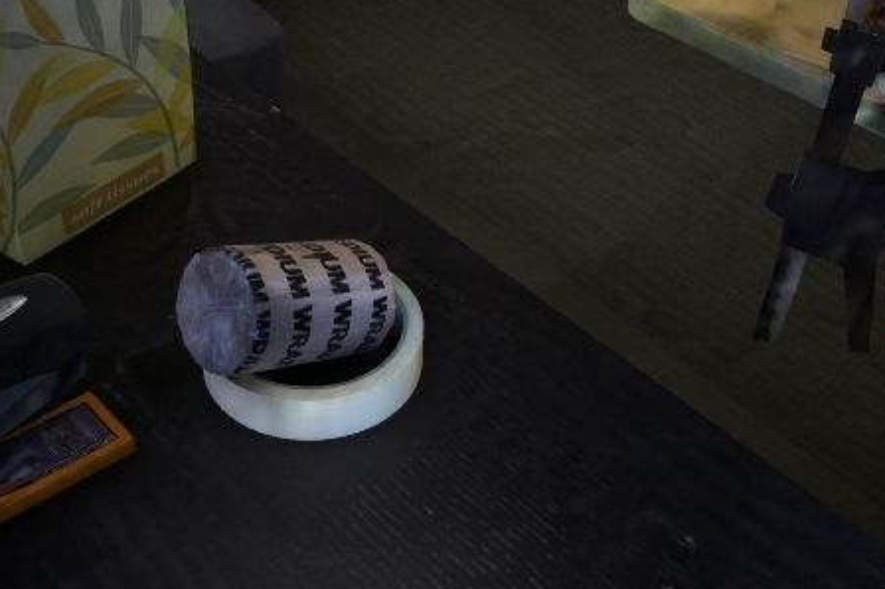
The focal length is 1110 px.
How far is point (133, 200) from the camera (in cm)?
56.3
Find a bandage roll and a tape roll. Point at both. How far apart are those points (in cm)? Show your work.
Bandage roll: at (289, 291), depth ≈ 43.0 cm
Tape roll: at (374, 400), depth ≈ 45.2 cm
Gap in the image plane ≈ 5.3 cm
Depth gap = 45.2 − 43.0 = 2.2 cm
Distance = √(gap in the image plane² + depth gap²) = √(5.3² + 2.2²) = 5.7 cm
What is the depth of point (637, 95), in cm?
213.1
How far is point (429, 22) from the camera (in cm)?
227.4
